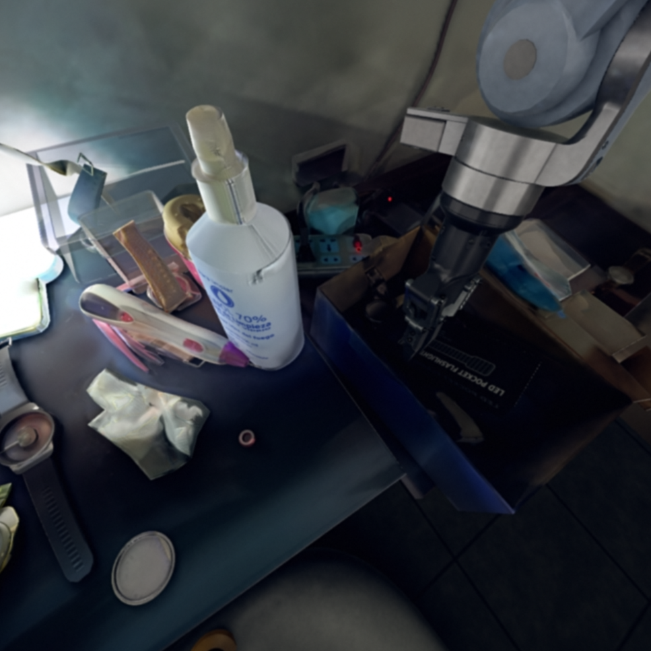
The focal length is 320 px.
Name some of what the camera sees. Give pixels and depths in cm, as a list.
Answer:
- white alcohol bottle (253, 253): 20.0 cm
- crumpled white tissue (126, 422): 27.9 cm
- twisted strap (73, 167): 37.5 cm
- dark grey watch (34, 447): 28.0 cm

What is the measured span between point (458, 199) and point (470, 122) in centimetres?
5.3

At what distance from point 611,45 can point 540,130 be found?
0.269ft

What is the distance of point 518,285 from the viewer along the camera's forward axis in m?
0.42

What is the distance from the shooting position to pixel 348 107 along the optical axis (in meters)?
0.57

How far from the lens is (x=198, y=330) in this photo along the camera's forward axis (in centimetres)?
31.3

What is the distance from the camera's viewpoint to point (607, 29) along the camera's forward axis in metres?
0.16

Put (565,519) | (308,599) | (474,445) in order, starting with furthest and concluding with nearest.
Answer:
(565,519)
(308,599)
(474,445)

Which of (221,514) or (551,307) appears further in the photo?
(551,307)

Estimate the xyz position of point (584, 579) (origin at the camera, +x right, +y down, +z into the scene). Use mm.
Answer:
(602, 591, 749)

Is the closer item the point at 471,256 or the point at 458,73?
the point at 471,256

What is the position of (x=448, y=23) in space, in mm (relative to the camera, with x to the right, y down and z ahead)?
(212, -522, 545)

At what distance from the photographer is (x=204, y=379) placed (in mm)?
322

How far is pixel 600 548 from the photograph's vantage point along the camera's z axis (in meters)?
0.78

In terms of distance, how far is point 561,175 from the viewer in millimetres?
212

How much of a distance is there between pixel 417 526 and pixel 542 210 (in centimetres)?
78.4

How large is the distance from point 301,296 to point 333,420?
0.913ft

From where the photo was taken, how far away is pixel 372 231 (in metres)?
0.63
